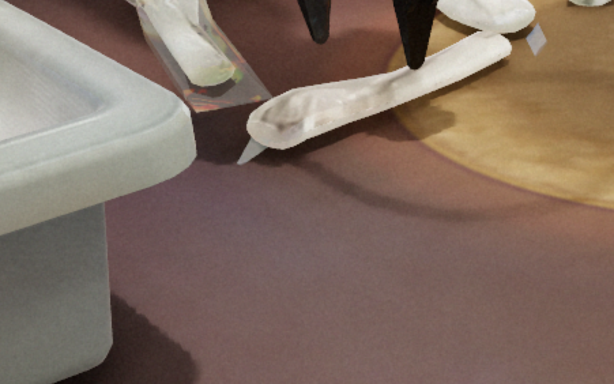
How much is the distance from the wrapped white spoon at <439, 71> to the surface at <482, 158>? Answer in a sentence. The distance of the wrapped white spoon at <439, 71> from the surface at <482, 158> is about 3.2 in.
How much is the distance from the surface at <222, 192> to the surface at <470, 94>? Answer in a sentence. The distance of the surface at <222, 192> from the surface at <470, 94> is about 5.5 in.
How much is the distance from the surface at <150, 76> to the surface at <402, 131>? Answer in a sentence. The distance of the surface at <150, 76> from the surface at <402, 131> is about 6.1 in.
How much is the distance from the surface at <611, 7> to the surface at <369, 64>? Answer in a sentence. The distance of the surface at <611, 7> from the surface at <369, 64> is about 5.4 in.
